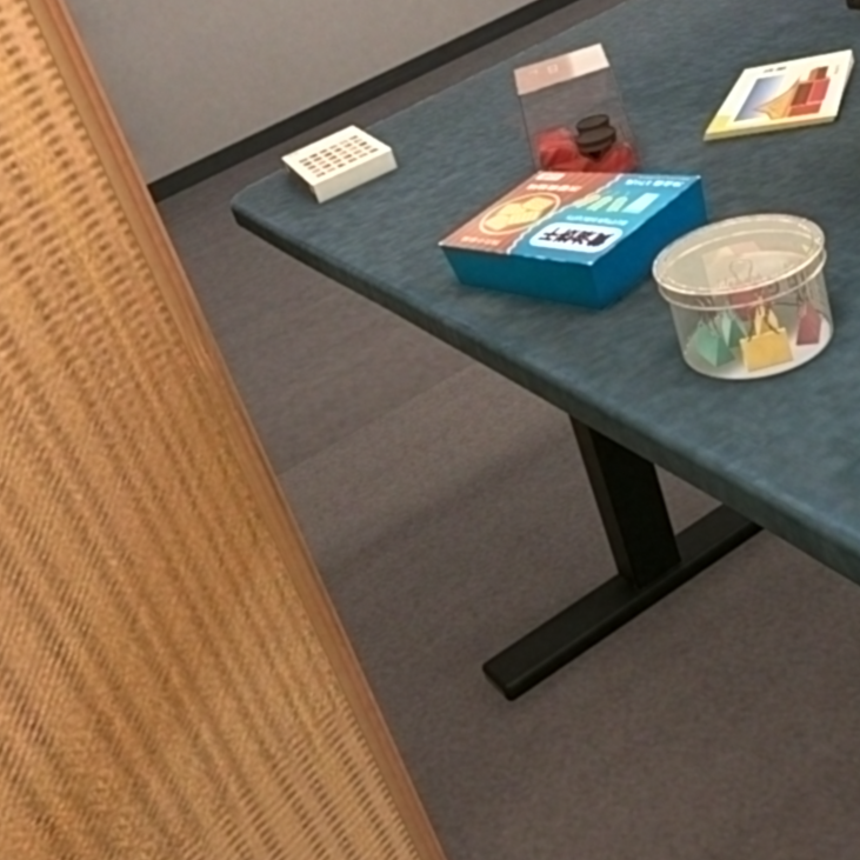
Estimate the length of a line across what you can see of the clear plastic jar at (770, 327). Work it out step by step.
True size ~ 8.7 cm
Endpoints: (681, 346), (830, 315)
Size in pixels = sqrt((830 - 681)**2 + (346 - 315)**2) = 152 px
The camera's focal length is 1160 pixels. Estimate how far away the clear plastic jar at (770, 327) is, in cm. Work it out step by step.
Distance = focal length * true size / size in pixels = 1160 * 8.7 / 152 = 66.4 cm
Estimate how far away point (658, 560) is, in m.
1.620
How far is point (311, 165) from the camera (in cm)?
131.1
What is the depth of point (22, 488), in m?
0.927
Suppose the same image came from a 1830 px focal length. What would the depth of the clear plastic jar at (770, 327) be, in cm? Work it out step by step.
Distance = focal length * true size / size in pixels = 1830 * 8.7 / 152 = 104.7 cm
